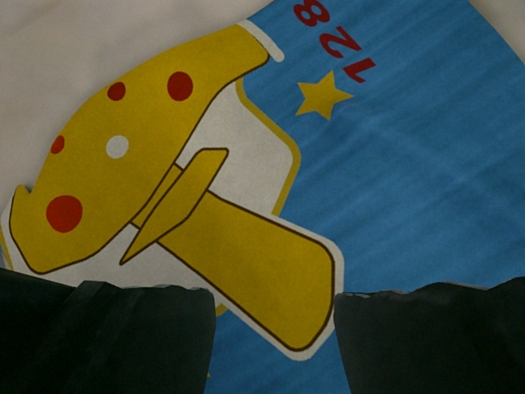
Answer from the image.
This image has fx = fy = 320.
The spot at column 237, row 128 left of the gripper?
yes
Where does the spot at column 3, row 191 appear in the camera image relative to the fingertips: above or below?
above
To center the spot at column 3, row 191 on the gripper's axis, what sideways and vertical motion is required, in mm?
171 mm left, then 27 mm down
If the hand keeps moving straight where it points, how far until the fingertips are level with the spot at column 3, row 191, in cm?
~12 cm
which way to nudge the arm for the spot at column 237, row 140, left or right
left
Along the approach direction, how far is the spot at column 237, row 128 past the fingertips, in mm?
~103 mm
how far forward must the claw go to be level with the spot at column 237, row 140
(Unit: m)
~0.10 m
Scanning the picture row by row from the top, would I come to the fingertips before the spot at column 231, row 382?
yes
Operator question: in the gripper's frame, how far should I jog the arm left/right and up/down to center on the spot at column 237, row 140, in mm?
17 mm left, then 13 mm up
